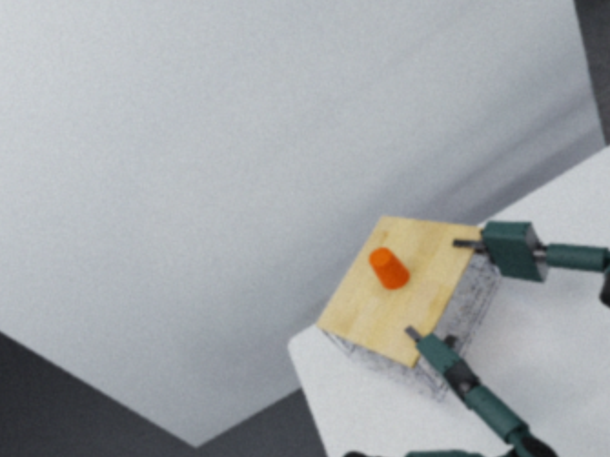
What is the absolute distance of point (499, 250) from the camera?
3.215 feet

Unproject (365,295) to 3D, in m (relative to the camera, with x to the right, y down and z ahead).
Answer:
(0.126, 0.164, 1.095)

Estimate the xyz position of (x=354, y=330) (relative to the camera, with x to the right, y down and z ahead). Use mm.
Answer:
(96, 237, 1044)

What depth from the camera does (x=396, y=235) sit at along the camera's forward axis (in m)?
1.173

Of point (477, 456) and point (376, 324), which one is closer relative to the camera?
point (477, 456)

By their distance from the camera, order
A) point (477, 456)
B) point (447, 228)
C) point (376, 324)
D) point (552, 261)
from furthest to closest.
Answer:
1. point (447, 228)
2. point (376, 324)
3. point (552, 261)
4. point (477, 456)

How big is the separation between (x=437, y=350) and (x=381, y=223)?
448mm

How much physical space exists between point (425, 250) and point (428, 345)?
0.294 meters

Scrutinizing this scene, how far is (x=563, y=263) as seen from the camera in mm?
929

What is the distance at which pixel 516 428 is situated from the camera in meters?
0.776

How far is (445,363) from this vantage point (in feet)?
2.709

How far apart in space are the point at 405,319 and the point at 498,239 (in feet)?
0.803

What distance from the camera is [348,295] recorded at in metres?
1.118

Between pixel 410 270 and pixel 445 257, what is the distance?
0.078 m

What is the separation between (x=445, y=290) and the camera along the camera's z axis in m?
1.007

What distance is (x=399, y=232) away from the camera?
1.176 m
